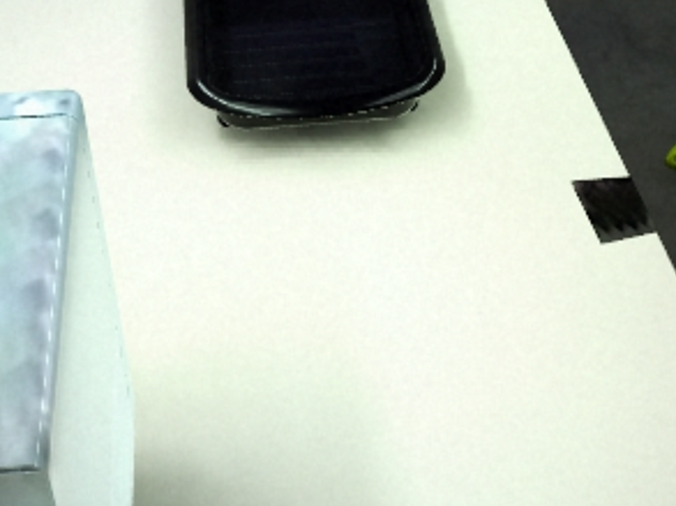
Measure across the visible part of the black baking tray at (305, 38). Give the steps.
True span ~ 15.1 cm
Edges: (184, 20), (426, 2)
Span in the image = sqrt((426 - 184)**2 + (20 - 2)**2) = 243 px
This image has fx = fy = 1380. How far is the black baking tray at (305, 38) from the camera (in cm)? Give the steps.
Depth = focal length * true span / span in the image = 1380 * 15.1 / 243 = 85.8 cm
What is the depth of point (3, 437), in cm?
38.1
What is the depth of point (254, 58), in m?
0.873
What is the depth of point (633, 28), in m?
2.273
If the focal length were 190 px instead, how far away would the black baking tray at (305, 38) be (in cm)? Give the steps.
Depth = focal length * true span / span in the image = 190 * 15.1 / 243 = 11.8 cm
